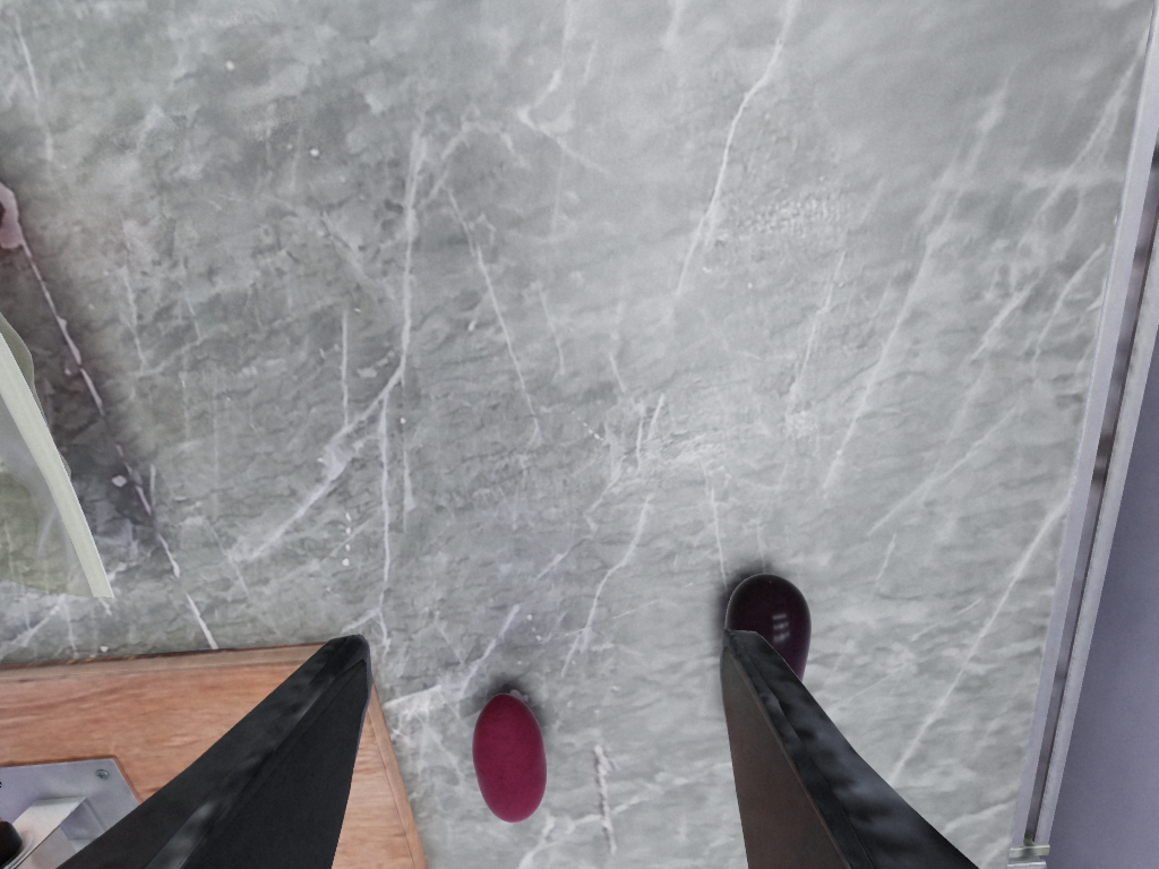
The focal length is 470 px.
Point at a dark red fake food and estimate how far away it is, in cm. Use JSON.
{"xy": [514, 768], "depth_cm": 26.5}
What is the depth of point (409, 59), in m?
0.20
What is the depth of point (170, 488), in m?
0.26
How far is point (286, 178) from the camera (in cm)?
21.3
